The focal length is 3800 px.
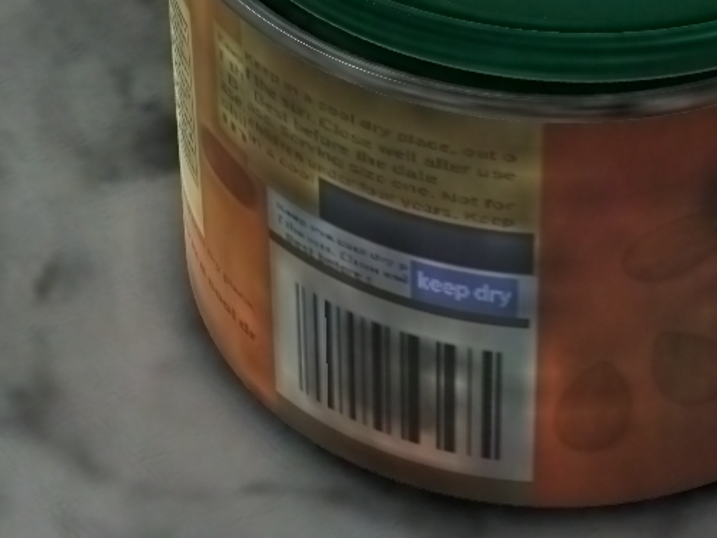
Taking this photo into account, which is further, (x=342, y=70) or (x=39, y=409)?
(x=39, y=409)

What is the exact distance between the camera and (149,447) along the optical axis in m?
0.419

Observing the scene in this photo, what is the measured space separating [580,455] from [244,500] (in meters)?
0.038

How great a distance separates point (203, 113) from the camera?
0.399 meters

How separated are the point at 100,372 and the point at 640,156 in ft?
0.270

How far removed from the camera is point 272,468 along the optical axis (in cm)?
41.7

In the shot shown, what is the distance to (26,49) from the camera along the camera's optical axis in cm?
46.4

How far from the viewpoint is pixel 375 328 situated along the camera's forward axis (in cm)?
39.6

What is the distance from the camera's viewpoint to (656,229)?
0.379 meters

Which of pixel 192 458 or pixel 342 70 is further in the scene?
pixel 192 458

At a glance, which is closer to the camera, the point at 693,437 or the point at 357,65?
the point at 357,65

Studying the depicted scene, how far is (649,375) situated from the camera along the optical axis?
0.395 m

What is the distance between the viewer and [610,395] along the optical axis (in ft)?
1.301

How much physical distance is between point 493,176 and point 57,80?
100mm

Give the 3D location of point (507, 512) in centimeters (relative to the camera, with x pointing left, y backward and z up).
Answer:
(-1.6, -41.2, -2.6)

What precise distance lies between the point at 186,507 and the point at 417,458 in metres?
0.026

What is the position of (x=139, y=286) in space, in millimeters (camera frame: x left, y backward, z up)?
(25, -436, -2)

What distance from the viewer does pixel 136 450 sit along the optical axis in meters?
0.419

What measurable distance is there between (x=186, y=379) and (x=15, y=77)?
5.4 cm

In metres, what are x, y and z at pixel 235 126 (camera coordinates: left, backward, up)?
(0.013, -0.392, 0.015)
